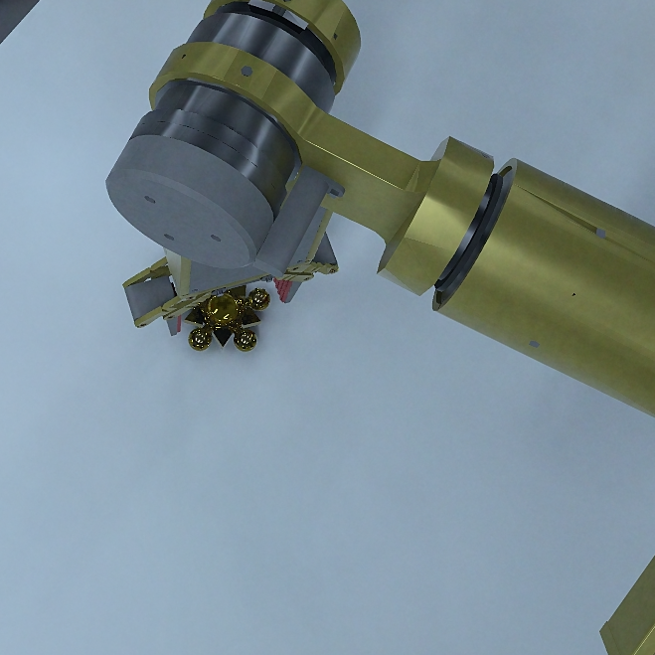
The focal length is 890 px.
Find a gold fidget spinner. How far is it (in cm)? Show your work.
Position in the image: (221, 309)
Edge pixels: (185, 318), (258, 318)
Size in pixels = 258 - 185 = 73 px
Physical size ~ 5.6 cm
Distance = focal length * physical size / size in pixels = 890 * 5.6 / 73 = 68.3 cm
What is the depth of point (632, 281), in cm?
31.6
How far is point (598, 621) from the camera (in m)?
0.662
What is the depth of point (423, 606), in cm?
65.3
